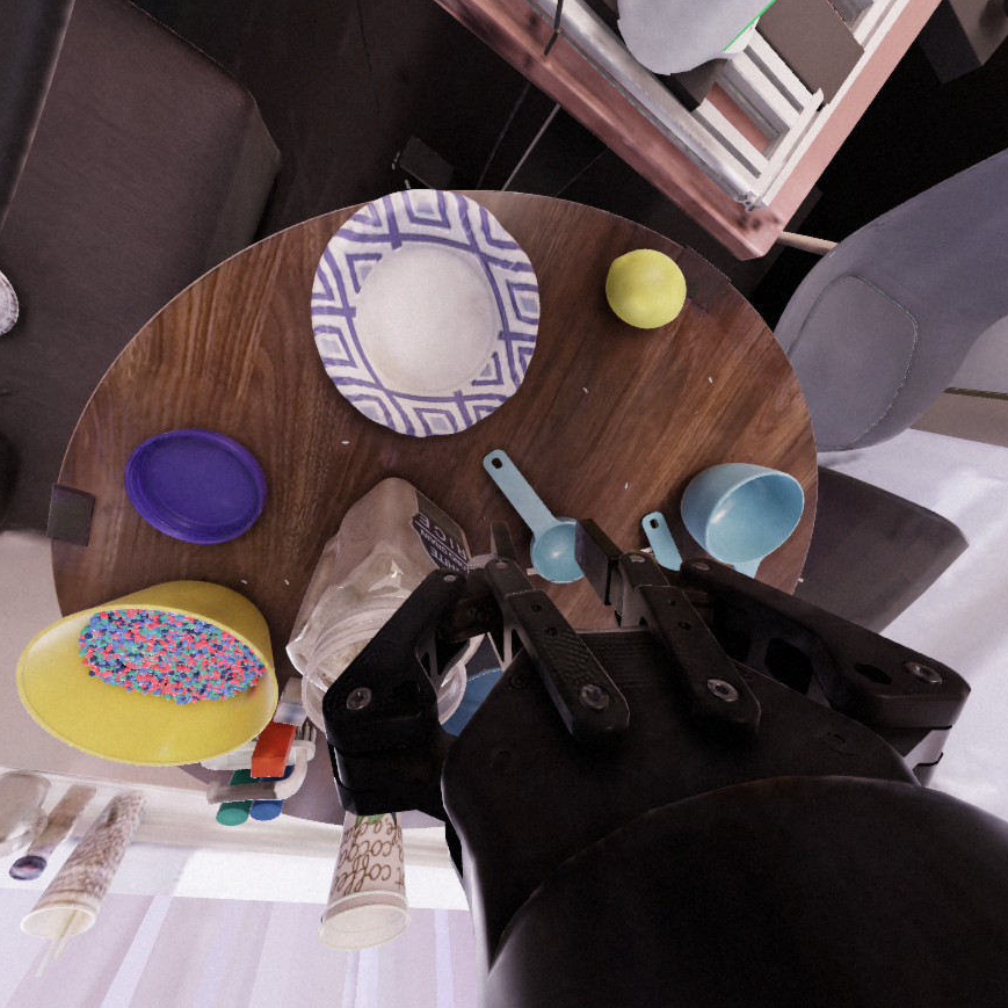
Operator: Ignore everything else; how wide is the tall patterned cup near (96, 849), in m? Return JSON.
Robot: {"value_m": 0.080}
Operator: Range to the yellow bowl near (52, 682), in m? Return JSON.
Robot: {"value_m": 0.277}
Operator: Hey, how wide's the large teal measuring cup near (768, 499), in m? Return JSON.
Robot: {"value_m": 0.096}
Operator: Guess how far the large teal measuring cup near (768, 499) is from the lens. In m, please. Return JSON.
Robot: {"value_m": 0.339}
